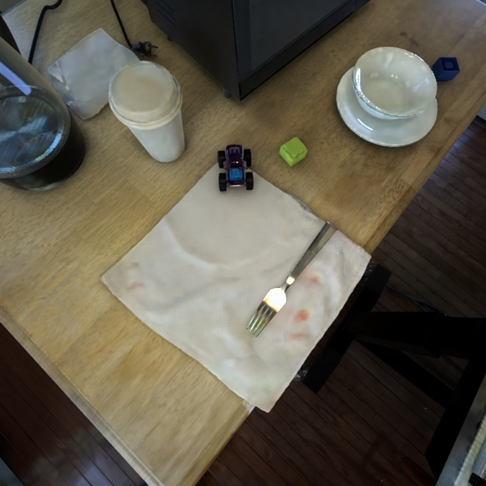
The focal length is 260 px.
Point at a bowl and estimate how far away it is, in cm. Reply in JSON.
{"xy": [374, 111], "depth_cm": 41.6}
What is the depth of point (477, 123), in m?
1.574
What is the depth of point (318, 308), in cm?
37.3
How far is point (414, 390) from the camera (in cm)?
119.2
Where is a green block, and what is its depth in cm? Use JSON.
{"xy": [290, 152], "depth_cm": 41.2}
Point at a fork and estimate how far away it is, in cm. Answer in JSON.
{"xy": [276, 300], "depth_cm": 37.3}
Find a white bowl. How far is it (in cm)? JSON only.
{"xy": [405, 74], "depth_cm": 45.7}
